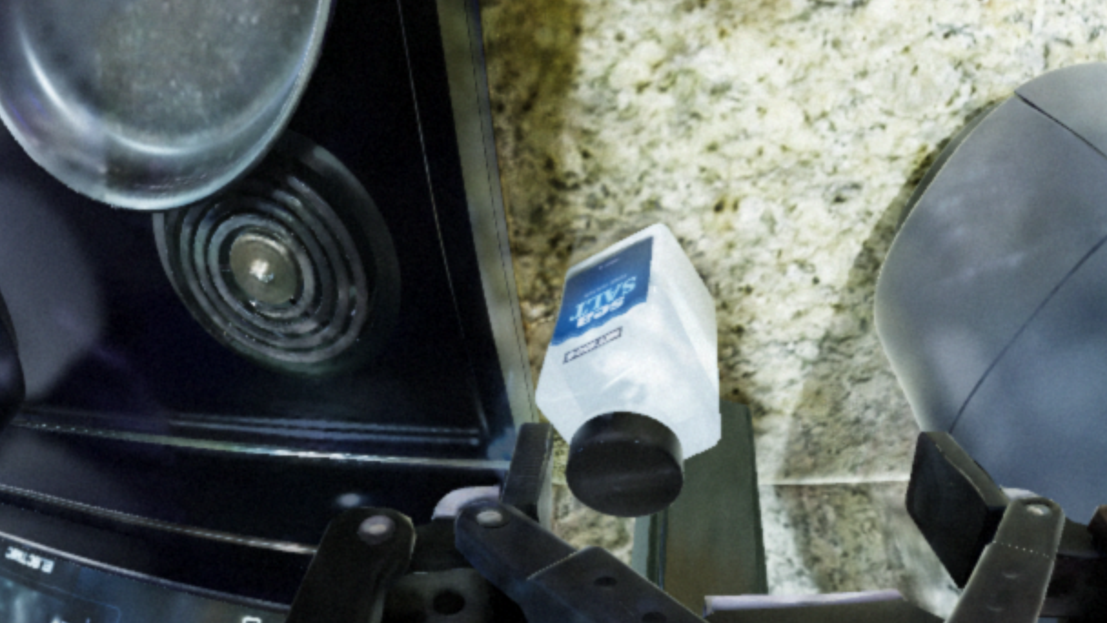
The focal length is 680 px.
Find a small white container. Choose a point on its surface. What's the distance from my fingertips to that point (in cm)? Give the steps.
Where the fingertips would meet: pixel (732, 442), depth ~ 16.8 cm
Small white container: pixel (623, 336), depth ~ 33.2 cm
Forward = object depth - fingertip depth = 33.2 - 16.8 = 16.4 cm
Right of the fingertips ~ -3.1 cm
Down from the fingertips ~ -2.4 cm
Straight-line distance = sqrt(forward**2 + right**2 + down**2) = sqrt(16.4**2 + (-3.1)**2 + (-2.4)**2) = 16.9 cm
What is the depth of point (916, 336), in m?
0.325
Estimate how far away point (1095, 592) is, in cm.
10.4
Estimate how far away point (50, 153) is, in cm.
28.9
